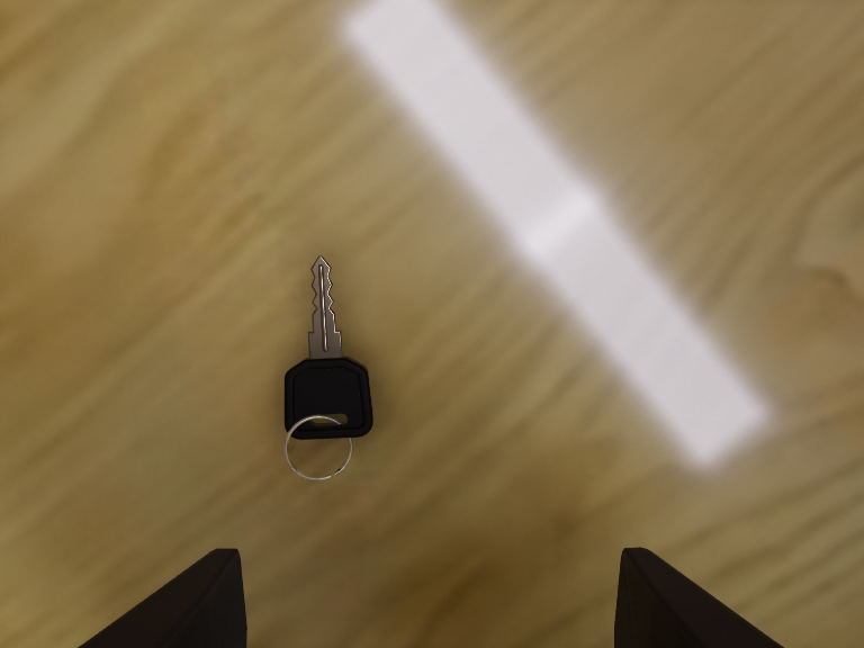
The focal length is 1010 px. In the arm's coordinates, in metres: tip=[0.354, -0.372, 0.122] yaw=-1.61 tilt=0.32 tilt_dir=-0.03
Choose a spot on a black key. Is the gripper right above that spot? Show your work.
Black key: at (314, 390)
Going straight down, the gripper lands at: (432, 400)
Offset right in the image ≈ -0.028 m
Offset up in the image ≈ 0.004 m
Image right, in the arm's axes = (cos(yaw), sin(yaw)) = (cos(-1.61), sin(-1.61)) = (-0.039, -0.999)
Image up, in the arm's axes = (-sin(yaw), cos(yaw)) = (0.999, -0.039)
Move = offset right × image right + offset up × image up = -0.028 × (-0.039, -0.999) + 0.004 × (0.999, -0.039) = (0.005, 0.028) m
Target = tip + move = (0.354, -0.372) + (0.005, 0.028) = (0.359, -0.344) m
Length of the move = √(0.005² + 0.028²) = 0.028 m
Lined up (within 0.02 m)? 0.028 ≥ 0.02, so no
